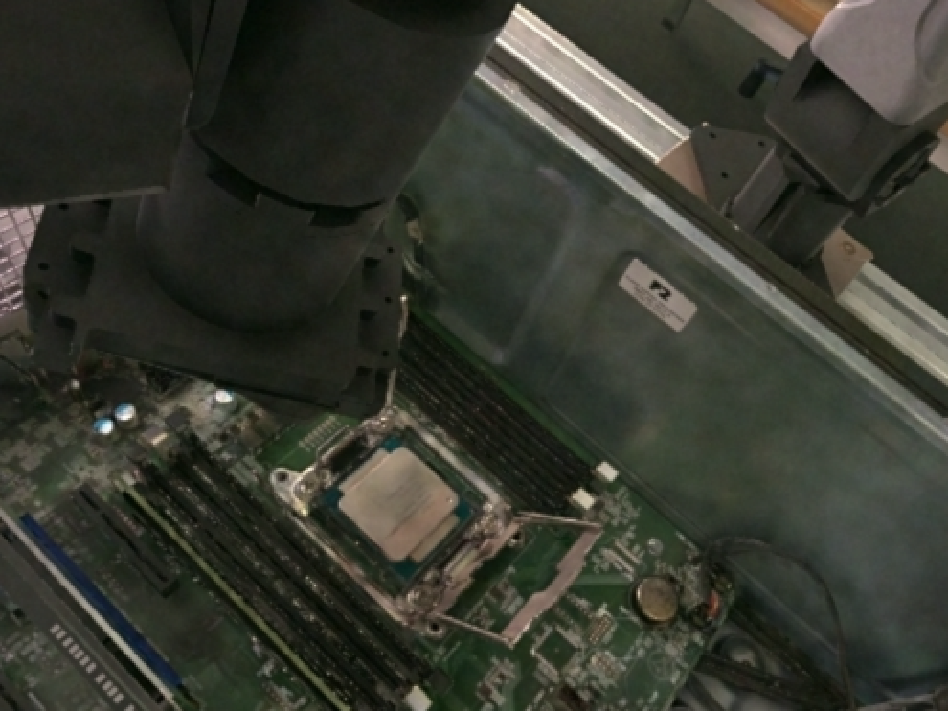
Set the gripper width for the silver cpu at column 420, row 503: how wide is it? [inches] -> Probably around 2.0 inches.
